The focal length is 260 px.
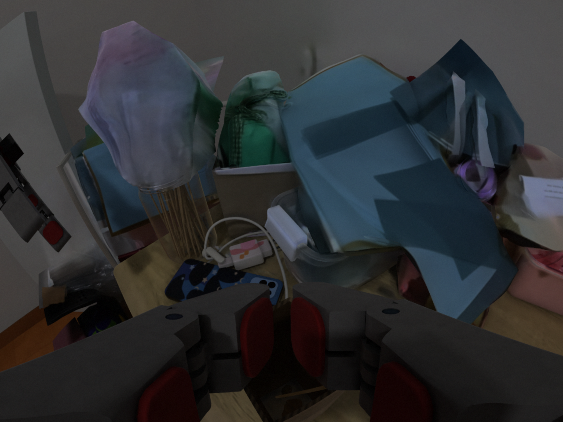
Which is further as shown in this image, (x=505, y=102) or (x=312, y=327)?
(x=505, y=102)

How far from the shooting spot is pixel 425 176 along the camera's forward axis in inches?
14.59

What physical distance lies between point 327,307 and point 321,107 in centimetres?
44.7

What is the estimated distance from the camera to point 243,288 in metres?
0.12

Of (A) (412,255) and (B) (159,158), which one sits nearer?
(A) (412,255)

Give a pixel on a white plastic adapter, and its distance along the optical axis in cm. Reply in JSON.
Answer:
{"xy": [288, 229], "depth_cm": 29.0}

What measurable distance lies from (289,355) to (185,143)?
27.8 centimetres

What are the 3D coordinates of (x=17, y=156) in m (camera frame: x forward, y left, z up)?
(0.246, 0.397, 0.083)

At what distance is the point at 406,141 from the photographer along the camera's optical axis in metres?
0.40

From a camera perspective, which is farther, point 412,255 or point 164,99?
point 164,99

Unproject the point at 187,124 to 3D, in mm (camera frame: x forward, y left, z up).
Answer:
(310, 120, 111)

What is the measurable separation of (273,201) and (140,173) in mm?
183

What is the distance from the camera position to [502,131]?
0.32 m

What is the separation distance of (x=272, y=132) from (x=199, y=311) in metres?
0.42

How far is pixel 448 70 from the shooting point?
1.274 feet

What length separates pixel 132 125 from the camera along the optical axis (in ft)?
0.88

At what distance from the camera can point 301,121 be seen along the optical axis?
18.08 inches

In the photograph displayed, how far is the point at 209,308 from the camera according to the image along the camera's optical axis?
0.290 ft
